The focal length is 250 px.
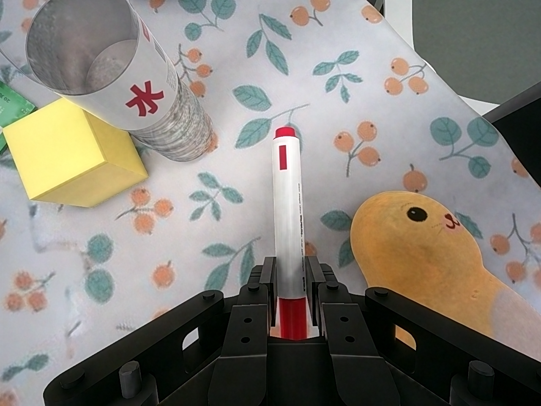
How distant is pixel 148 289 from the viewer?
267 millimetres

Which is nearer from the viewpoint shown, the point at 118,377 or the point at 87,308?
the point at 118,377

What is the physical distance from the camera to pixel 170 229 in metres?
0.272

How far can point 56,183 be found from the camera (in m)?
0.212

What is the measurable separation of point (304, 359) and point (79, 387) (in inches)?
2.28

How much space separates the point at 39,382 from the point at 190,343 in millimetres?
161

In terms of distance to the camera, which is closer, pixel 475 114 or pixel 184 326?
pixel 184 326

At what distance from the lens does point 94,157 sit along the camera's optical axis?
0.213 m

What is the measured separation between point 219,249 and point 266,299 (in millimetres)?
174

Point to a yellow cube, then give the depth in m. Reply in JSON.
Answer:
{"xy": [60, 149], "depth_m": 0.215}

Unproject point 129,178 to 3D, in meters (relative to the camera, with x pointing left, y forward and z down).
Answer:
(0.144, 0.259, -0.025)

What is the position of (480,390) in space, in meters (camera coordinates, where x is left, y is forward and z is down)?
(-0.052, 0.064, 0.047)

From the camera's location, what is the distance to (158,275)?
10.54 inches

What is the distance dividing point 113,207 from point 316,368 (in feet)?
0.924

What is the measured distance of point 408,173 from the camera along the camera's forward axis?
0.265 meters

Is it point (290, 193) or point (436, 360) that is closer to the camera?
point (436, 360)

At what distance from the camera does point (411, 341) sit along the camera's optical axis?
0.556 ft

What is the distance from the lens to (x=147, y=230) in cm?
27.4
